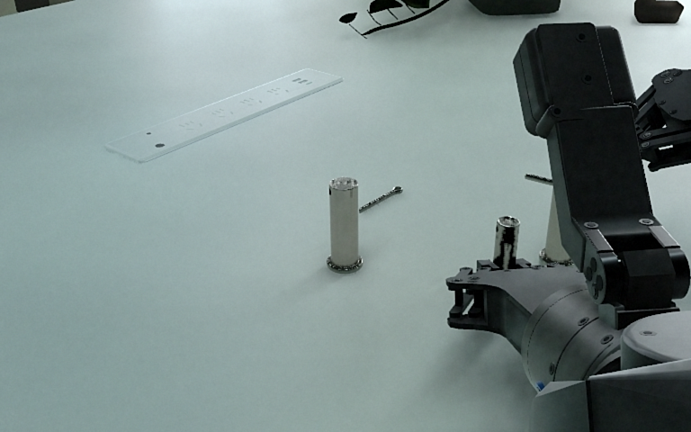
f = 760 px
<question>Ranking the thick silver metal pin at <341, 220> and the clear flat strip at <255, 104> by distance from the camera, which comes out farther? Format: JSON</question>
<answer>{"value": "clear flat strip"}</answer>
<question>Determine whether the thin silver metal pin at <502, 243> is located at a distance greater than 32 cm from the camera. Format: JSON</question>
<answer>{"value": true}</answer>
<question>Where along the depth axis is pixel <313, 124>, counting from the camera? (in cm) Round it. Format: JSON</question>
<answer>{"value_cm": 77}</answer>
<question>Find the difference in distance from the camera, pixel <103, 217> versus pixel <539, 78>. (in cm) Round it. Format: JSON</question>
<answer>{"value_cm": 29}</answer>
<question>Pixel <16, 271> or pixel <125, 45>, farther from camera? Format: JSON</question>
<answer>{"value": "pixel <125, 45>"}</answer>
